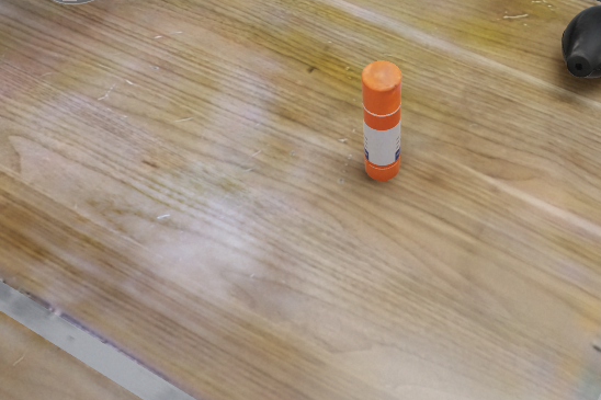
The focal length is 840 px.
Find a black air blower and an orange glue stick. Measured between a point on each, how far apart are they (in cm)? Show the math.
Black air blower: pixel (586, 53), depth ≈ 62.4 cm
Orange glue stick: pixel (382, 158), depth ≈ 59.4 cm
Offset in the image plane ≈ 17.2 cm
Depth offset = 62.4 - 59.4 = 3.0 cm
Total distance = √(offset in the image plane² + depth offset²) = √(17.2² + 3.0²) = 17.5 cm
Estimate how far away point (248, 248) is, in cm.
58.6
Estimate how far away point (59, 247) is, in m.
0.59
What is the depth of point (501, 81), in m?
0.67
